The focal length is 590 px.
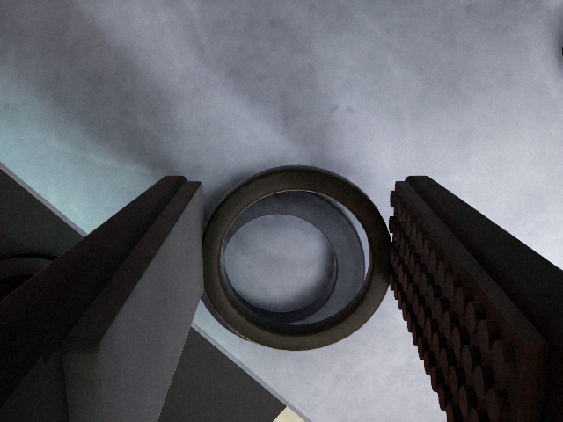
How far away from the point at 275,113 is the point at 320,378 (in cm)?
7.0

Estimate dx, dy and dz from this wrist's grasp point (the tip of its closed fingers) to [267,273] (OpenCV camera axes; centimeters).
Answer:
(-0.6, 1.2, 3.7)

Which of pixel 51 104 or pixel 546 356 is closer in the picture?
pixel 546 356

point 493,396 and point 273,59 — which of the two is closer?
point 493,396

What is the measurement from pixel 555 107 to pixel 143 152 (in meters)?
0.10

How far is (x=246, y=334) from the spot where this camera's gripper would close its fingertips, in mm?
22

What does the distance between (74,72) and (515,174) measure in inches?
4.16

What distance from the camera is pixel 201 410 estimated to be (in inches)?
23.97

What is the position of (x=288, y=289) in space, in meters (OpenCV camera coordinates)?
(0.002, 0.020, 0.149)

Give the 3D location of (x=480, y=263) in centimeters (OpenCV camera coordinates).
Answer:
(2.2, 0.6, 6.7)

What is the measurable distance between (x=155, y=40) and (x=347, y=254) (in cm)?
6.6

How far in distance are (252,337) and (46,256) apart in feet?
1.65

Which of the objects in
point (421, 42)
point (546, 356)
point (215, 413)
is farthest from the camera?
point (215, 413)

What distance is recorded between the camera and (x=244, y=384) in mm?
600

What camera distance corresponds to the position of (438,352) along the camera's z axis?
7.3 centimetres

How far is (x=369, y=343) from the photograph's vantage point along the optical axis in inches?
6.01

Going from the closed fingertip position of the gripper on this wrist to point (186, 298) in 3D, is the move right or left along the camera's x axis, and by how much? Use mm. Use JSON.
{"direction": "left", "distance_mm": 17}

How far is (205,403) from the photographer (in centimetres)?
60.7

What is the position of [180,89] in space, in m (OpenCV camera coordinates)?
(-0.023, -0.028, 0.137)

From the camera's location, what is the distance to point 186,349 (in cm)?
59.1

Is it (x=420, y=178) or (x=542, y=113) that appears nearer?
(x=420, y=178)

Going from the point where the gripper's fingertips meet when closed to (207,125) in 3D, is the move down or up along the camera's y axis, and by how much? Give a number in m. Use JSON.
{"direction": "up", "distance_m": 0.024}

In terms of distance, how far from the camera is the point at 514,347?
0.05m

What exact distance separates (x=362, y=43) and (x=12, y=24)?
7.9cm

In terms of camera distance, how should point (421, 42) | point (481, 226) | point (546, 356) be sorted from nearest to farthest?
point (546, 356) → point (481, 226) → point (421, 42)

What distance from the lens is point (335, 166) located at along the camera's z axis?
141 millimetres

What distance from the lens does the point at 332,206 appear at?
137 mm
